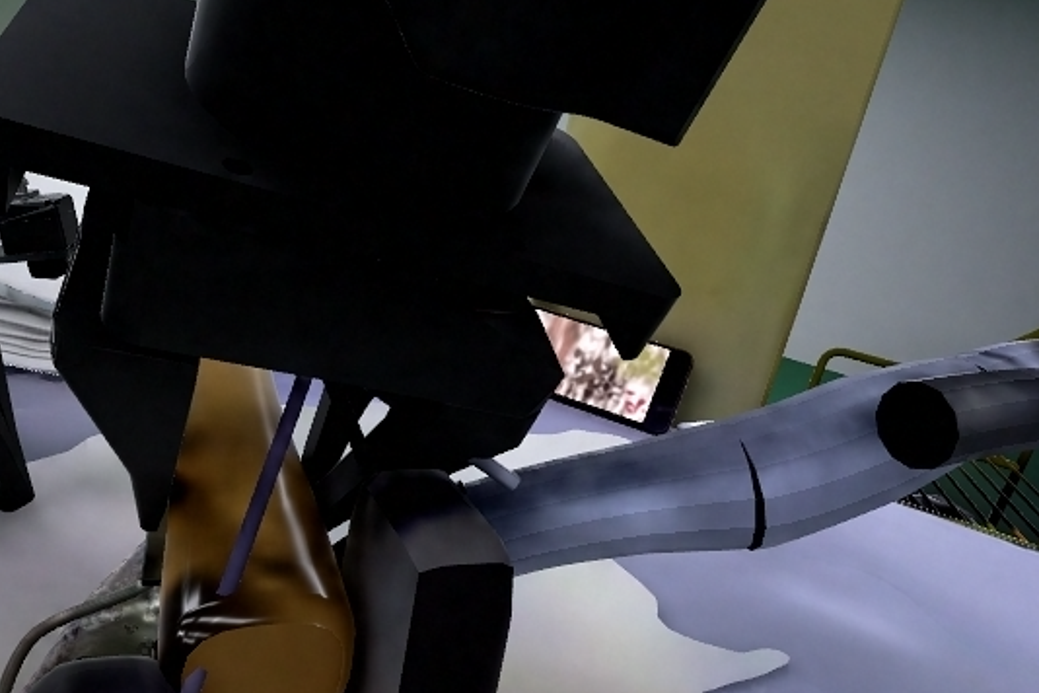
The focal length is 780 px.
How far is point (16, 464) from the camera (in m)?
0.36
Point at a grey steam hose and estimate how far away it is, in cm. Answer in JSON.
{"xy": [981, 403], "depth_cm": 13.6}
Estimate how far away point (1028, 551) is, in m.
0.59
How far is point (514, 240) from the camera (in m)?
0.12
